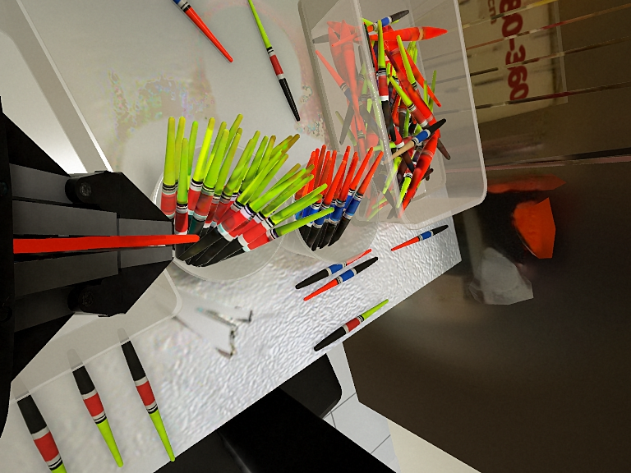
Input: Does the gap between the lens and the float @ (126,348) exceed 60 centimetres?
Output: No.
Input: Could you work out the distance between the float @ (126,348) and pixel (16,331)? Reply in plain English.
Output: The float @ (126,348) and pixel (16,331) are 20.9 centimetres apart.
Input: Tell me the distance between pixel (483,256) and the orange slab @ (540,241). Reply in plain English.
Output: The distance from pixel (483,256) to the orange slab @ (540,241) is 12.8 centimetres.
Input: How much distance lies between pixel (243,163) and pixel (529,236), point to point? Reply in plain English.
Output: The direct distance between pixel (243,163) and pixel (529,236) works out to 59.9 centimetres.
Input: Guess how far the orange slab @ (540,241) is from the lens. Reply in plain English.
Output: The orange slab @ (540,241) appears at a camera distance of 62.7 centimetres.
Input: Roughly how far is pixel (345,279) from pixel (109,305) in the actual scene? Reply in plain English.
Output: From pixel (345,279) to pixel (109,305) it is 30.4 centimetres.
